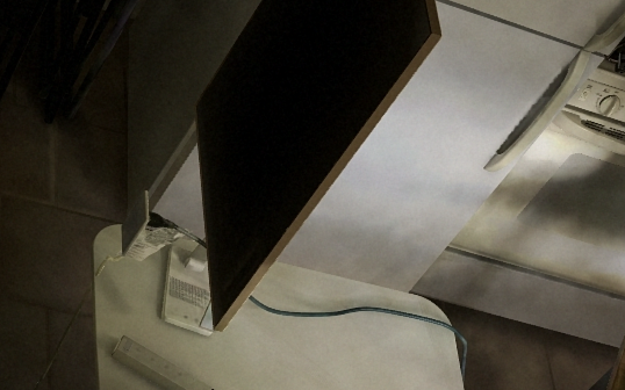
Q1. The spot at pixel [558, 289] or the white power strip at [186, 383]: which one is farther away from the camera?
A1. The spot at pixel [558, 289].

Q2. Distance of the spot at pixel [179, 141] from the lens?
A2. Roughly 4.60 m.

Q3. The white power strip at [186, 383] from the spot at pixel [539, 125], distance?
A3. Roughly 1.26 m.

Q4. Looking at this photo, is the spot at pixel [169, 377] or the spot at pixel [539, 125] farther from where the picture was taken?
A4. The spot at pixel [539, 125].

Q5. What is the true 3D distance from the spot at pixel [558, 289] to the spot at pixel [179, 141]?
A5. Roughly 1.14 m.

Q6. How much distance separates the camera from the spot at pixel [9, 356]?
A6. Roughly 4.40 m.

